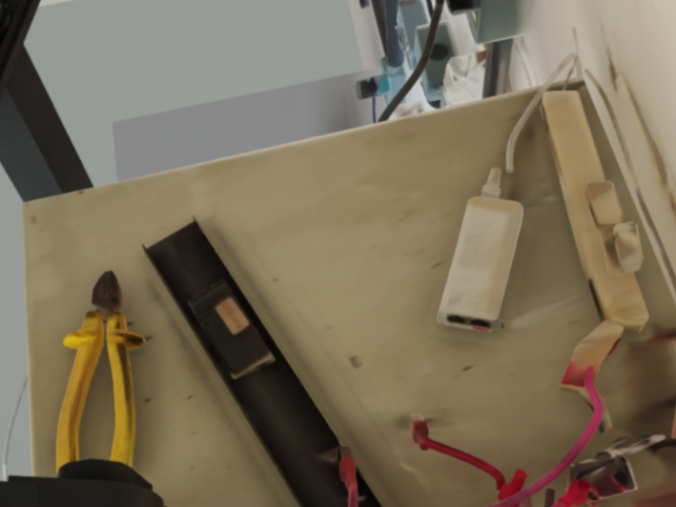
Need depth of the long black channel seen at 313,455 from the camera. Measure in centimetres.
roughly 85.6 centimeters
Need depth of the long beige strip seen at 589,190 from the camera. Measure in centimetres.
roughly 89.0 centimeters
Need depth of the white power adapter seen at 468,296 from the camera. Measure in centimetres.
roughly 87.2 centimeters
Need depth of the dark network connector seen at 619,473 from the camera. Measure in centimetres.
roughly 76.6 centimeters
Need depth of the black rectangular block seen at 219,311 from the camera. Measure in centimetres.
roughly 91.8 centimeters
